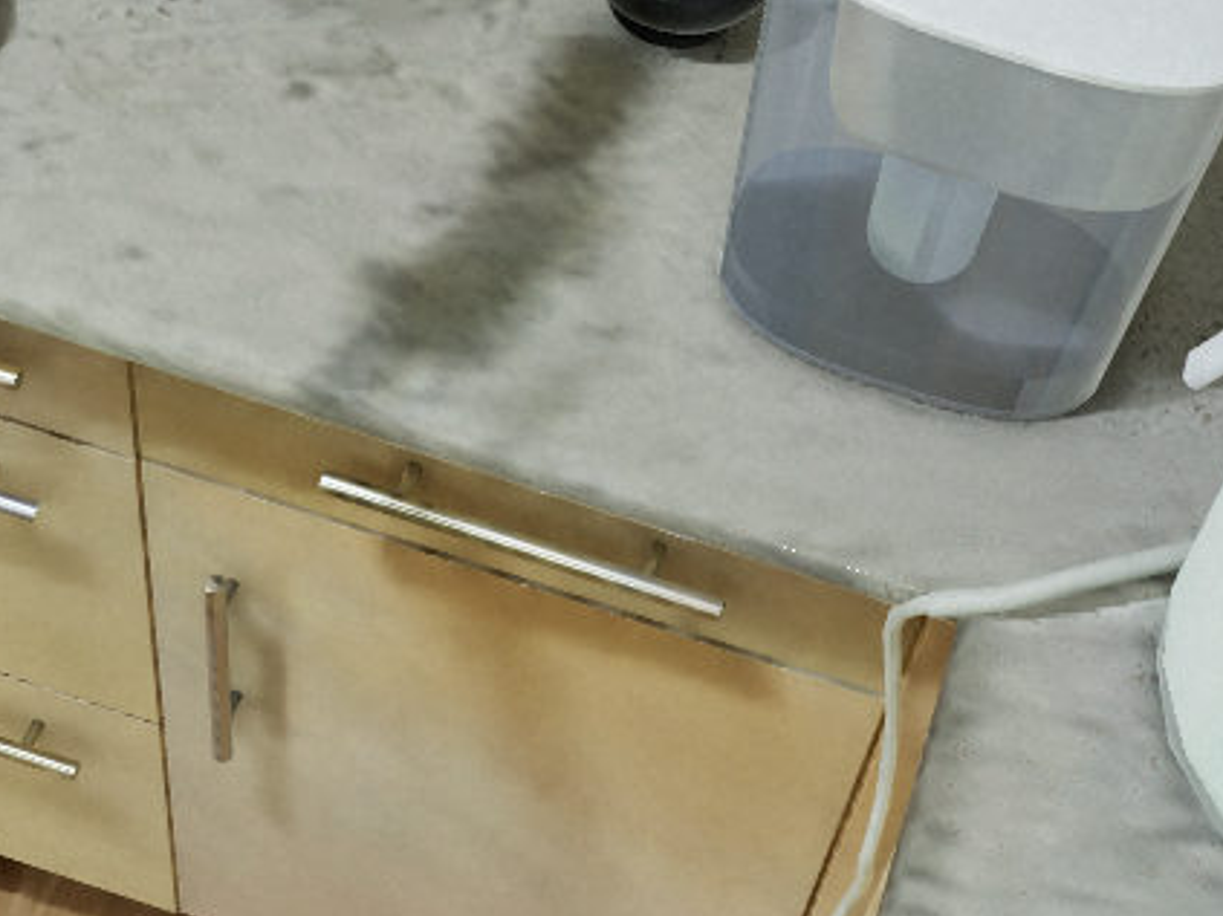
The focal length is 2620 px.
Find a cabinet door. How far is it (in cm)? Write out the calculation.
Position in the image: (547, 842)
Opposite edges: (159, 678), (810, 895)
Size in the image = √((810 − 159)² + (895 − 678)²) = 686 px
Actual size ≈ 41.0 cm
Distance from the camera = focal length × actual size / size in the image = 2620 × 41.0 / 686 = 156.6 cm
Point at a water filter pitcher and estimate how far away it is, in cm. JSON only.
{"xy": [877, 195], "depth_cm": 114.0}
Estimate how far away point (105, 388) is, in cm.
131.9
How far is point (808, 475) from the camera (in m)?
1.223
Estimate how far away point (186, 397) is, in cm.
130.8
